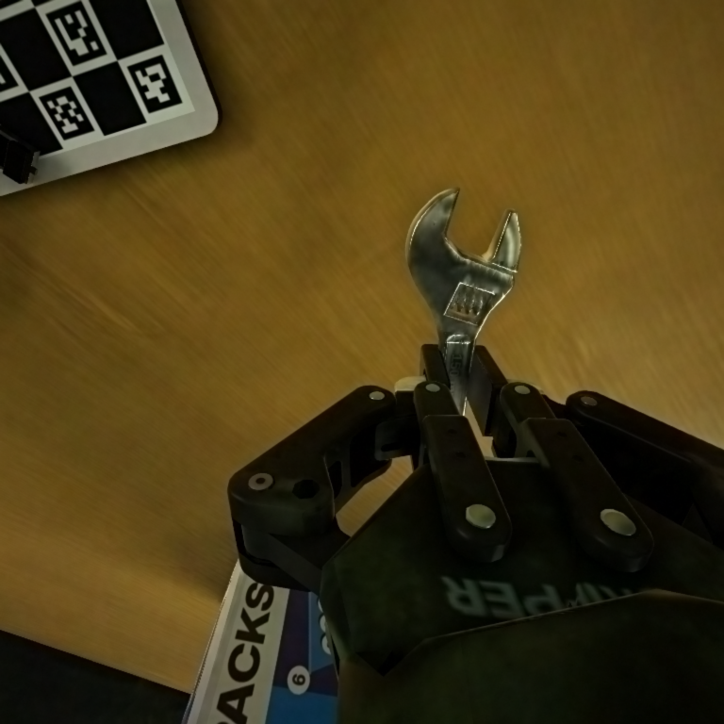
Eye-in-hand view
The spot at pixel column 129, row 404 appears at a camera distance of twenty-six centimetres.
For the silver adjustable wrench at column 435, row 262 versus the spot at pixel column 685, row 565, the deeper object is the silver adjustable wrench at column 435, row 262.
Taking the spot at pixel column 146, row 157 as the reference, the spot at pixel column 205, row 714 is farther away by seven centimetres.
